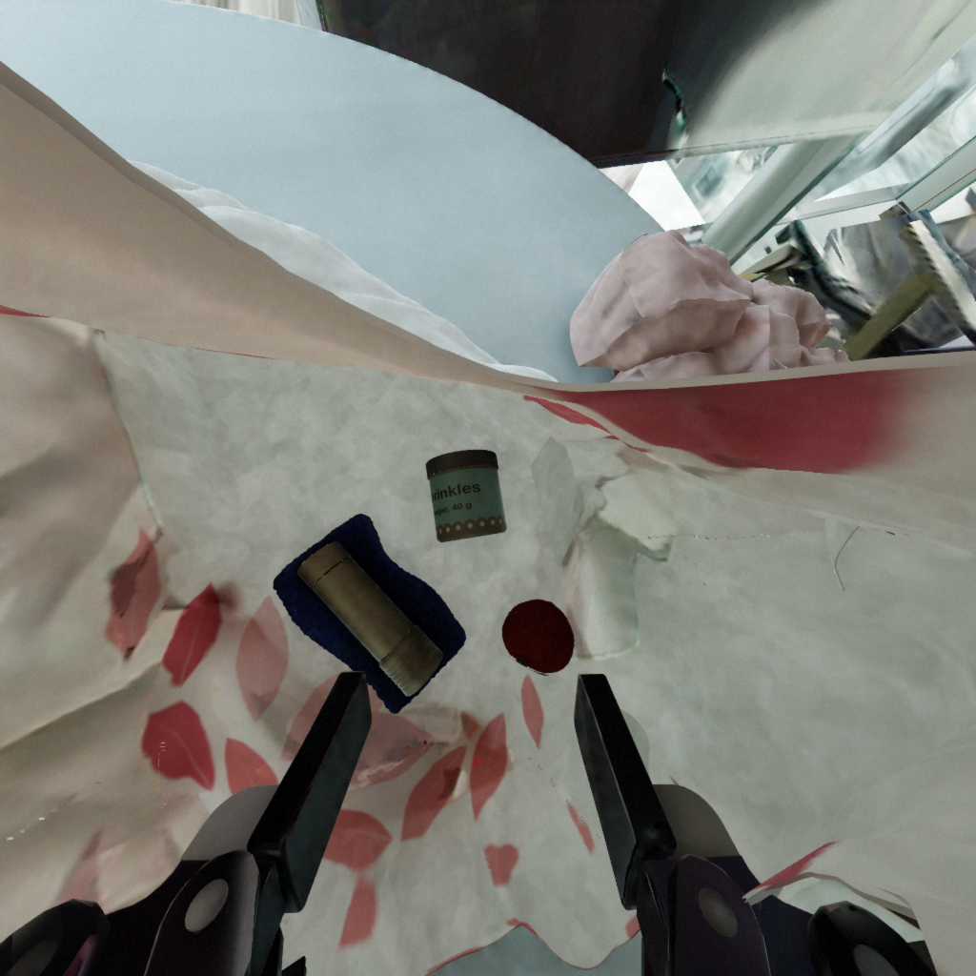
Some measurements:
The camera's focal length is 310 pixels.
Q1. Measure the bronze torch for me, longest side. Use cm.
A1. approx. 9.1cm

Q2. So how far away from us is the bronze torch in this picture? Use cm.
A2. approx. 16.2cm

